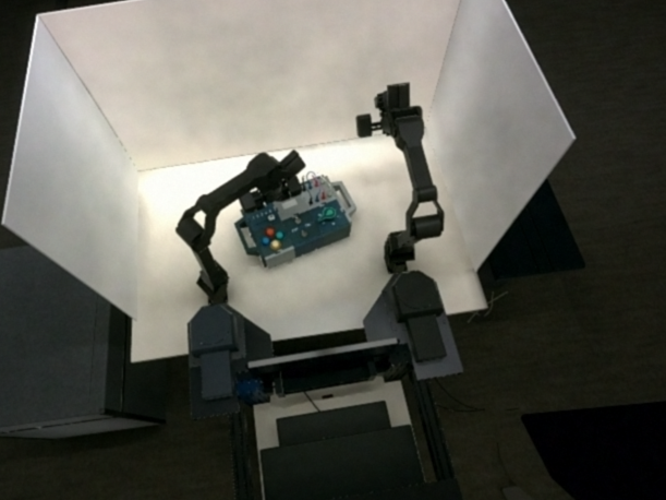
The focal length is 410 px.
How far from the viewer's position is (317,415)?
114.7cm

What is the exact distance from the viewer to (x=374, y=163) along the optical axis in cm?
156.3

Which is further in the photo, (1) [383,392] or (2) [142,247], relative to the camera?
(2) [142,247]

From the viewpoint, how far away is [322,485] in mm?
1037

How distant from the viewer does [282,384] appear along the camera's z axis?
3.680ft

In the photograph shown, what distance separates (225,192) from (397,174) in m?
0.763

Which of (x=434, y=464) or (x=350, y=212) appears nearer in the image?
(x=434, y=464)

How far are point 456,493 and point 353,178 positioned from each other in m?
1.036

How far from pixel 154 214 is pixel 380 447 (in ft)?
3.551

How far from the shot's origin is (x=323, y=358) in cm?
107.1

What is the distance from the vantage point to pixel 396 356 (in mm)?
1142

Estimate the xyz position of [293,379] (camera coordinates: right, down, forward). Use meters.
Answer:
(-0.110, 0.363, 1.129)

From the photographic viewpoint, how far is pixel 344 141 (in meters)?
1.608

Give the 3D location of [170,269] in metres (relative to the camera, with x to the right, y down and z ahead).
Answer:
(-0.553, 0.064, 1.356)

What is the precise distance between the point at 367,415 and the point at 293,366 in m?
0.263

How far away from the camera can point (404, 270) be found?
136.1 centimetres

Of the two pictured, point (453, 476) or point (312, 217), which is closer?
point (453, 476)

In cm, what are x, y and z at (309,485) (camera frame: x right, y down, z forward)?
(-6.2, 61.4, 103.6)

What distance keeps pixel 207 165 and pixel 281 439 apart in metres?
1.016

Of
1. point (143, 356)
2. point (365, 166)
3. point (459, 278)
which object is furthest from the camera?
point (365, 166)

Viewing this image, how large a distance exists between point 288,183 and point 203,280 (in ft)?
1.271

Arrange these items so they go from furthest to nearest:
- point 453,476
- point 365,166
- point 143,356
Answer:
point 365,166
point 143,356
point 453,476

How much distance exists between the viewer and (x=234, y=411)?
1057 millimetres
